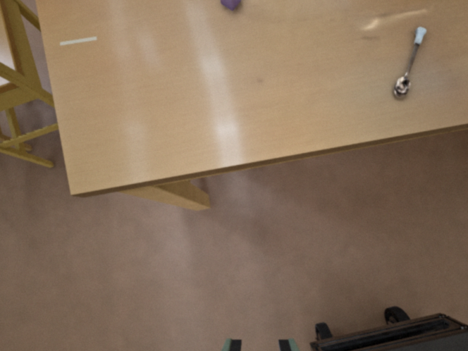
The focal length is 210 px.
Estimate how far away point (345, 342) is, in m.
0.773
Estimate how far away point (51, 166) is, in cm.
111.7
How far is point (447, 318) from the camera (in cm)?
78.5
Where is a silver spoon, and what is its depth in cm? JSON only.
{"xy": [404, 82], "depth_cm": 38.3}
